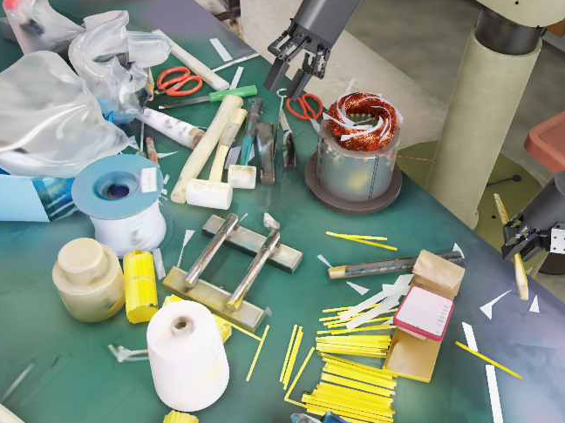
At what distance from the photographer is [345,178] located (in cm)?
115.8

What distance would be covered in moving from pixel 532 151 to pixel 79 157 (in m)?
1.281

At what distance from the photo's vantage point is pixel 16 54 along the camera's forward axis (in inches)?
60.99

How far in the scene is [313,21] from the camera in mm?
953

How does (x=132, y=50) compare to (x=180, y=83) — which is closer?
(x=132, y=50)

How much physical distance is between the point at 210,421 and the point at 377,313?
0.341 meters

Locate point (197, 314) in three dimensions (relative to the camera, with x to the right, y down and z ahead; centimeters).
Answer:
(-12.4, 15.1, 86.7)

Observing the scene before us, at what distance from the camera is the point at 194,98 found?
1.432 meters

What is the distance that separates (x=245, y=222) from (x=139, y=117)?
1.266 feet

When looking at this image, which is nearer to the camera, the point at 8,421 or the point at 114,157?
the point at 8,421

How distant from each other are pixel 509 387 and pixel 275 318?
41.0cm

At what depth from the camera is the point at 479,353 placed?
39.60 inches

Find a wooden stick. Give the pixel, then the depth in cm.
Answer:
(521, 283), 92.5 cm

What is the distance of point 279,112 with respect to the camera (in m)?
1.407

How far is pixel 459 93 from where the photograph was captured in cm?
137.4

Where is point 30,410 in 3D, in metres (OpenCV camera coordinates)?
(-0.393, 0.311, 0.937)

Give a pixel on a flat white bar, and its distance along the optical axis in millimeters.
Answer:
(191, 62), 1503 millimeters

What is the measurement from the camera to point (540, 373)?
0.983 metres

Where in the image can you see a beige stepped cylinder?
(94, 277)

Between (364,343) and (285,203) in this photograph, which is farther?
(285,203)
